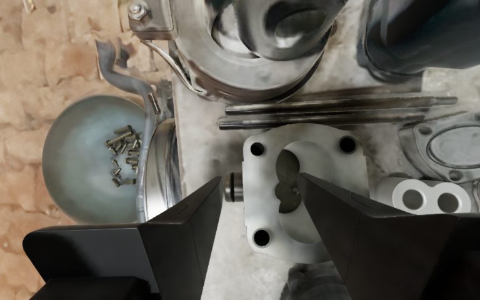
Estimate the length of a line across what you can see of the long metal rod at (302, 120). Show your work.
Actual size ≈ 23.0 cm
Edges: (219, 125), (424, 115)
Size in the image = √((424 − 219)² + (125 − 115)²) = 205 px
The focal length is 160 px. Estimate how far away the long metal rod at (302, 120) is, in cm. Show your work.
Depth = focal length × actual size / size in the image = 160 × 23.0 / 205 = 18.0 cm
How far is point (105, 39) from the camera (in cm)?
43.1
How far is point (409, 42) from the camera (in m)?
0.14
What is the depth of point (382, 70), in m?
0.19
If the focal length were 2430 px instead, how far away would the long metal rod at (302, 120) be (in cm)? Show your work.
Depth = focal length × actual size / size in the image = 2430 × 23.0 / 205 = 272.6 cm
